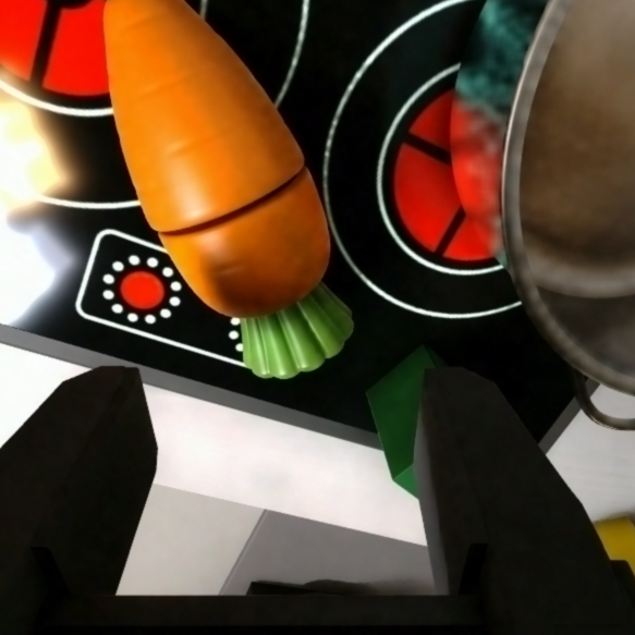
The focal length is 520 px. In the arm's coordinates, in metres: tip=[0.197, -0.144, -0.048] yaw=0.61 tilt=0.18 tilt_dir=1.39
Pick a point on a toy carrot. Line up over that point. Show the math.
Toy carrot: pixel (194, 156)
Going straight down, the gripper lands at: (280, 336)
Offset right in the picture: about -0.016 m
Offset up in the picture: about 0.044 m
Picture right, in the arm's axes = (cos(yaw), sin(yaw)) = (cos(0.61), sin(0.61)) = (0.820, 0.573)
Picture up, in the arm's axes = (-sin(yaw), cos(yaw)) = (-0.573, 0.820)
Move = offset right * picture right + offset up * picture up = -0.016 * (0.820, 0.573) + 0.044 * (-0.573, 0.820) = (-0.038, 0.027) m
Target = tip + move = (0.197, -0.144) + (-0.038, 0.027) = (0.159, -0.117) m
Length of the move = sqrt((-0.038)^2 + 0.027^2) = 0.047 m
Already lined up (within 0.02 m)? 0.047 >= 0.02, so no
